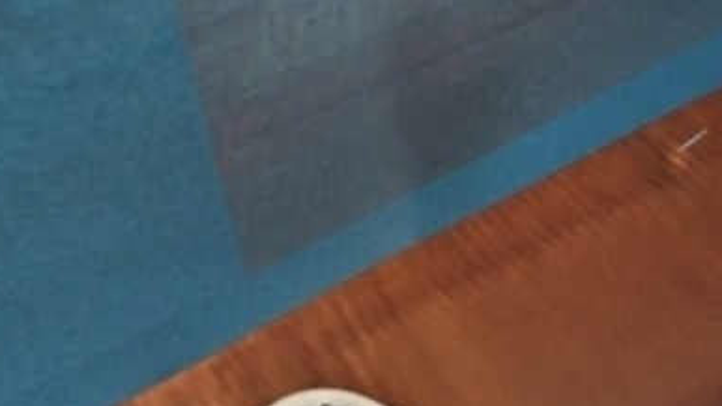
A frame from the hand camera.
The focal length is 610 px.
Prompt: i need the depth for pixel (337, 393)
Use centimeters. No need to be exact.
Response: 13 centimeters.

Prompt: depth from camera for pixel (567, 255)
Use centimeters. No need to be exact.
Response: 18 centimeters.

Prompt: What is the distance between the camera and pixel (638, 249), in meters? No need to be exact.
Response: 0.18 meters.

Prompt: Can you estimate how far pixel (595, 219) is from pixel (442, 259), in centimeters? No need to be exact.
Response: 5 centimeters.

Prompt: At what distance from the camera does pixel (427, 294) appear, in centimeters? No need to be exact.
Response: 17 centimeters.

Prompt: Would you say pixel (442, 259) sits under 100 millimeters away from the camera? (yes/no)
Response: No.

